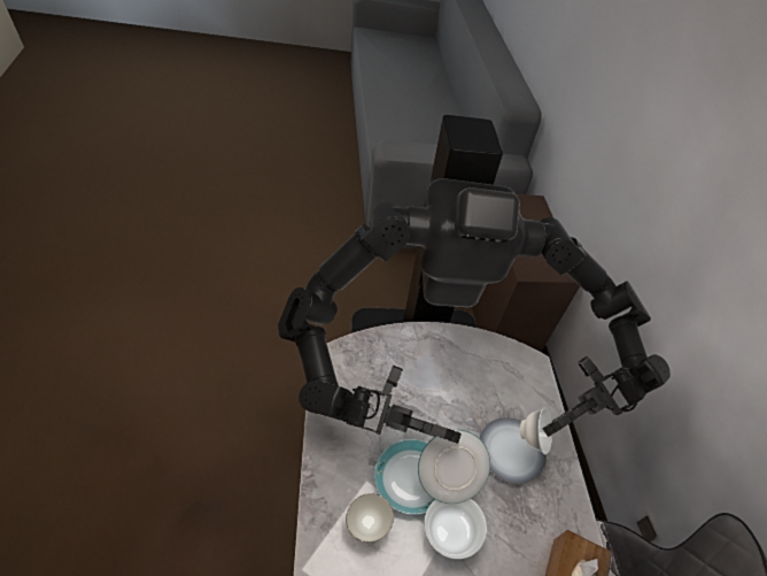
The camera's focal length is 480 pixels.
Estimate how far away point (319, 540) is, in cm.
117.4
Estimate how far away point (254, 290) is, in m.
2.556
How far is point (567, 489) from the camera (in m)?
1.377
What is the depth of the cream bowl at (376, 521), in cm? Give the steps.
Physical span ~ 11.3 cm
Opposite edges: (369, 493), (369, 542)
Span in pixels = 542 - 493 = 49 px
Distance from the camera = focal length * physical span / span in pixels = 480 * 11.3 / 49 = 110.7 cm
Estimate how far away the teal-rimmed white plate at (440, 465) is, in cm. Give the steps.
Physical span ~ 18.7 cm
Opposite edges: (417, 466), (490, 466)
Span in pixels = 490 - 417 = 73 px
Distance from the camera = focal length * physical span / span in pixels = 480 * 18.7 / 73 = 123.0 cm
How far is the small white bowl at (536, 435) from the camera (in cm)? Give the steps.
Physical span ~ 9.3 cm
Opposite edges: (536, 411), (536, 449)
Span in pixels = 449 - 411 = 38 px
Distance from the camera = focal length * physical span / span in pixels = 480 * 9.3 / 38 = 117.5 cm
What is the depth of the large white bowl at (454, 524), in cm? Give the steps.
Physical span ~ 15.6 cm
Opposite edges: (424, 530), (486, 528)
Span in pixels = sqrt((486 - 424)**2 + (530 - 528)**2) = 62 px
Distance from the camera = focal length * physical span / span in pixels = 480 * 15.6 / 62 = 120.8 cm
